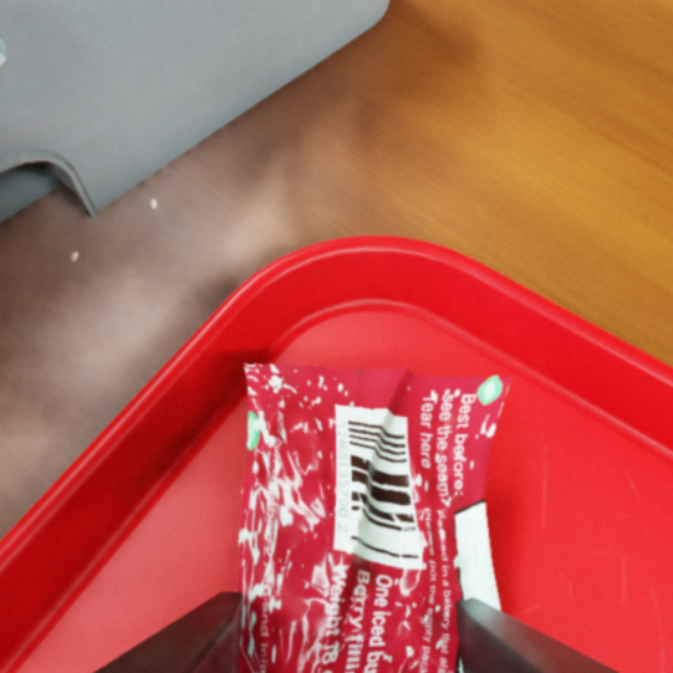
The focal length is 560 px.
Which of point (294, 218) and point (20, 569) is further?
point (294, 218)

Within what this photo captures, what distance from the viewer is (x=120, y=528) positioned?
0.133m

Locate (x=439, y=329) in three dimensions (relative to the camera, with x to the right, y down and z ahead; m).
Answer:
(0.030, -0.002, 0.165)

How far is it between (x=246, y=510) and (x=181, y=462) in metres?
0.045

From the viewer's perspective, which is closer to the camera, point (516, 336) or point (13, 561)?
point (13, 561)

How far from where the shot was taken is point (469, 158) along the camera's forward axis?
205mm

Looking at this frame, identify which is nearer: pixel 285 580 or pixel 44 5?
pixel 285 580

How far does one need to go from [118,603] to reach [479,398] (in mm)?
95

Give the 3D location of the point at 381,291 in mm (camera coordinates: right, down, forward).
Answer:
(13, -13, 166)

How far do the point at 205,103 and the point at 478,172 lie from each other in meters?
0.098

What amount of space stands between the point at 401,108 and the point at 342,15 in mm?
43

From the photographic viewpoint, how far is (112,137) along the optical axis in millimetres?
172

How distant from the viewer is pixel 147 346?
0.162 m

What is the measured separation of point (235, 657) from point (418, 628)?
30 mm

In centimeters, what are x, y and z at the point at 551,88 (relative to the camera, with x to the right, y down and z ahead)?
(8.5, -9.8, 22.6)

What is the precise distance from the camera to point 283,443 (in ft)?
0.359

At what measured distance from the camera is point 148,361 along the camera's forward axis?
160mm

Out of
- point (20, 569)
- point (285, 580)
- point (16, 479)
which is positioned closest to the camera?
point (285, 580)

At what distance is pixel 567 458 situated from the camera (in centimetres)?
14.8

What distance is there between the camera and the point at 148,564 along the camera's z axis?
130mm

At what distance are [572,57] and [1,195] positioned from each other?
0.223 metres

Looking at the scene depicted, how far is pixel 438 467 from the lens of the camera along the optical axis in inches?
4.40

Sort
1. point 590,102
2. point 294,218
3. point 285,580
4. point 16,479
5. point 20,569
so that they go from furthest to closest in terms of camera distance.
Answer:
point 590,102 → point 294,218 → point 16,479 → point 20,569 → point 285,580
